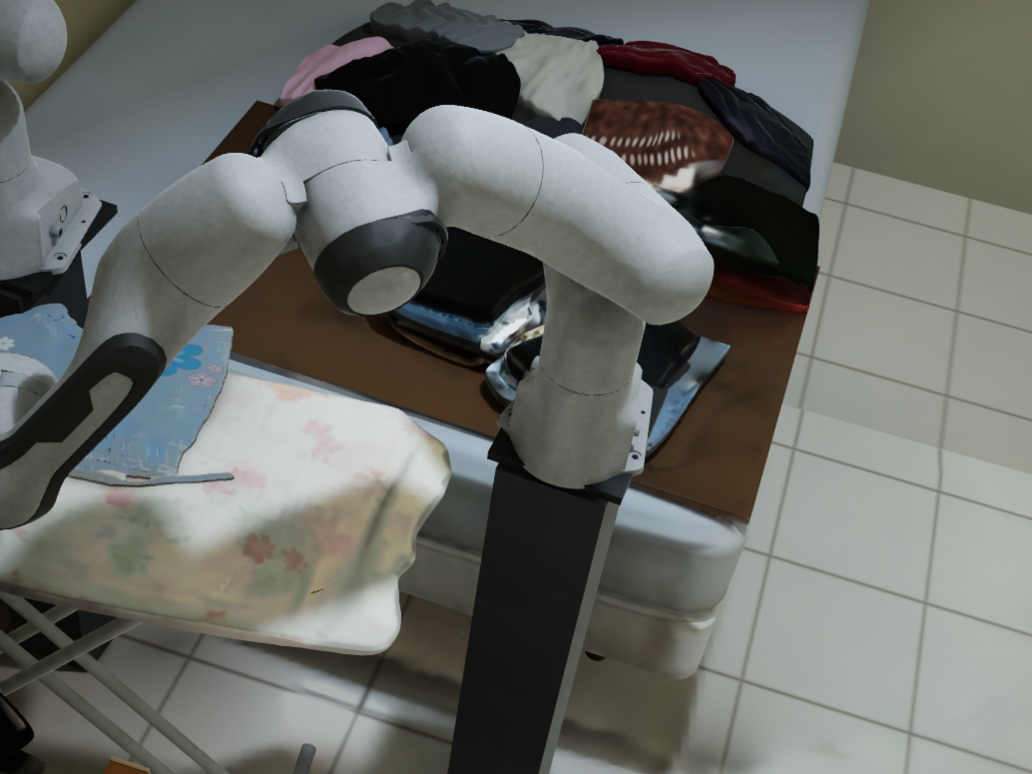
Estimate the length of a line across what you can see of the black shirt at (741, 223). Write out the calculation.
Physical size ~ 25.3 cm
Opposite edges: (677, 200), (818, 251)
Size in the image = sqrt((818 - 677)**2 + (251 - 200)**2) = 150 px
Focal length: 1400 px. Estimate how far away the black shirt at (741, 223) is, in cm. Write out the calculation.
Distance = focal length * physical size / size in the image = 1400 * 25.3 / 150 = 236.1 cm
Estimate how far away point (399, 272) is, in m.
1.199
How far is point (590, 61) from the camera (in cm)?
248.4
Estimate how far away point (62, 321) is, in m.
1.744
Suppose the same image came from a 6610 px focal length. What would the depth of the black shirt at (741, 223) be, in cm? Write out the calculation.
Distance = focal length * physical size / size in the image = 6610 * 25.3 / 150 = 1114.9 cm
